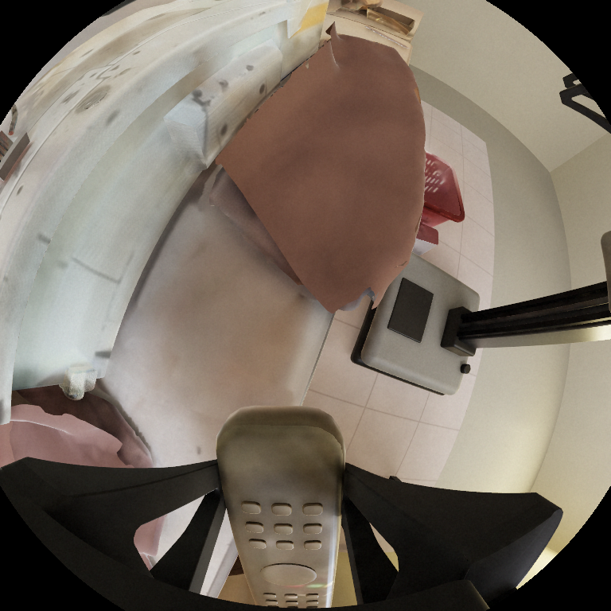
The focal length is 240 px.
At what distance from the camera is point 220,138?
136 millimetres

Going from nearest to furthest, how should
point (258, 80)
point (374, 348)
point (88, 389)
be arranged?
point (88, 389), point (258, 80), point (374, 348)

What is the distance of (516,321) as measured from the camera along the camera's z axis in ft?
1.654

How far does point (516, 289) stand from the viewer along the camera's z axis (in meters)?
1.182

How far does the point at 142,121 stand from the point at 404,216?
6.63 inches

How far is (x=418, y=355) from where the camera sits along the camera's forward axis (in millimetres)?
802

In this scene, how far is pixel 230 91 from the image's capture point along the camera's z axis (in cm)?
11.1

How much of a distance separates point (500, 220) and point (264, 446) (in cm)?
192.5

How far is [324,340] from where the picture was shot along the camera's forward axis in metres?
0.152

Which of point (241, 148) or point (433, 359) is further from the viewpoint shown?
point (433, 359)

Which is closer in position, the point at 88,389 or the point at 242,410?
the point at 242,410

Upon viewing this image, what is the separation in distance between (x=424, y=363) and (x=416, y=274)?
33.2cm

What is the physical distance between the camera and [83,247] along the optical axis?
0.260 ft

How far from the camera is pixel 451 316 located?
0.815 m

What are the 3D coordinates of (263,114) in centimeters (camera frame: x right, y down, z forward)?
(-2.5, -11.4, 11.4)

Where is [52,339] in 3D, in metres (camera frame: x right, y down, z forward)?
(-0.122, 0.016, 0.071)

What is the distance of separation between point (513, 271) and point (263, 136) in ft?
5.836
